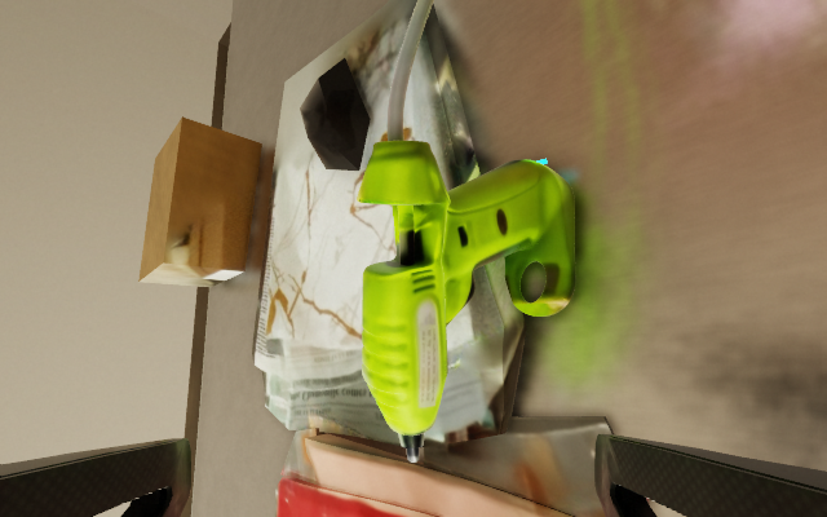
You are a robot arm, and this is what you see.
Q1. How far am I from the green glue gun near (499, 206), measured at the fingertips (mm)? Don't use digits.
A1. One hundred fifty-four millimetres

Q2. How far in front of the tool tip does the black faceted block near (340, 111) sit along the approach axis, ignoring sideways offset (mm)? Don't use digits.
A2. Two hundred ninety-two millimetres

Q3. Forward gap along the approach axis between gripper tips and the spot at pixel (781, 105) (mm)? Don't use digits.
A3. Ninety-five millimetres

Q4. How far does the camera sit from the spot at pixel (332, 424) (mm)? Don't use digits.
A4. Three hundred ninety-five millimetres

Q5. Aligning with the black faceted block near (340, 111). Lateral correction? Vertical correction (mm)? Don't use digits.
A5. Left: sixty-six millimetres, up: one hundred seventy-nine millimetres

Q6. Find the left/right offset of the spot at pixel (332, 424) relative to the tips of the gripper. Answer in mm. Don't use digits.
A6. Left: seventy-seven millimetres

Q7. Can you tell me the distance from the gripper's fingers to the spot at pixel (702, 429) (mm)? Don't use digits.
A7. One hundred seventy-three millimetres

